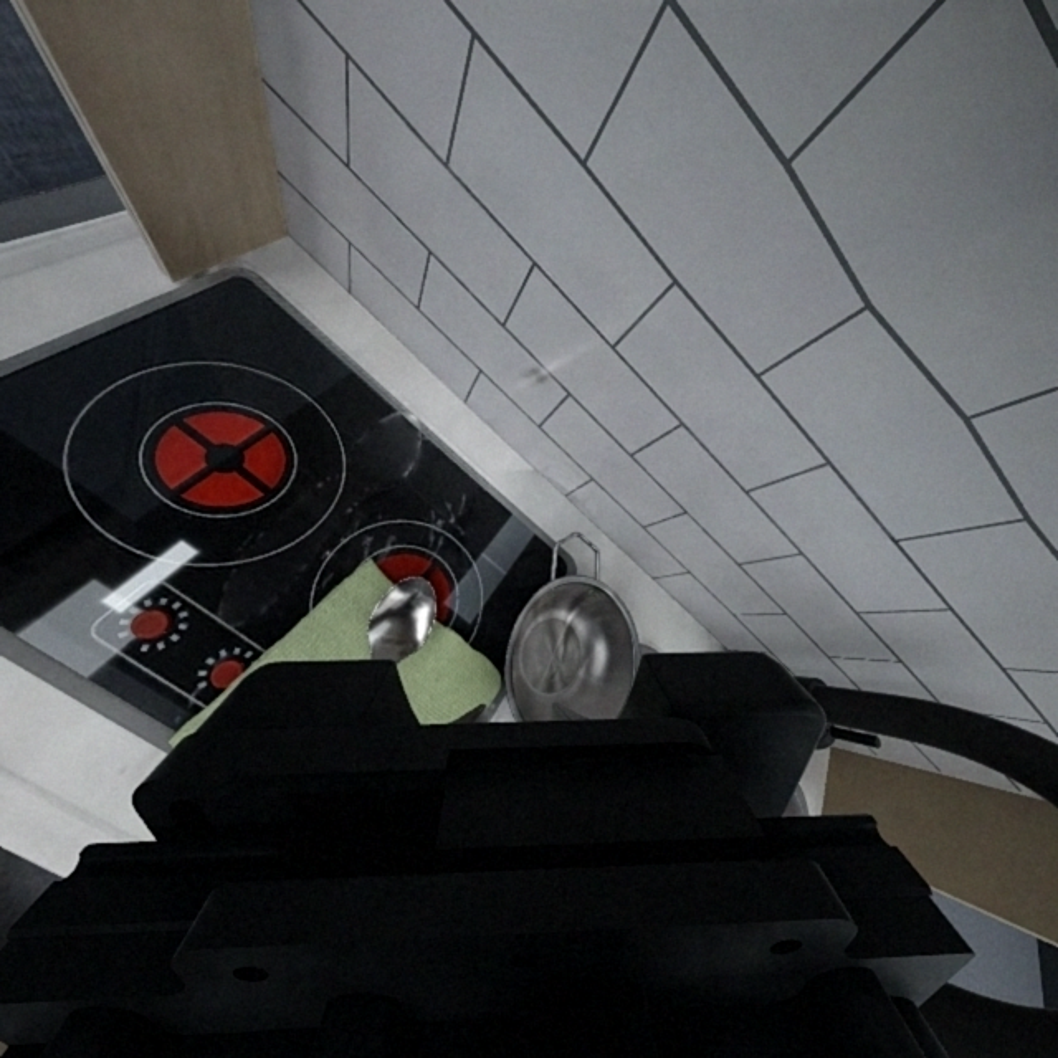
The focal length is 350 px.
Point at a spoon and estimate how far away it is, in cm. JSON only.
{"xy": [407, 629], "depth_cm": 19.1}
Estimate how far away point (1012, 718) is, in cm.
19.6
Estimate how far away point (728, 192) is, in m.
0.108
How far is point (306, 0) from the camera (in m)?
0.129
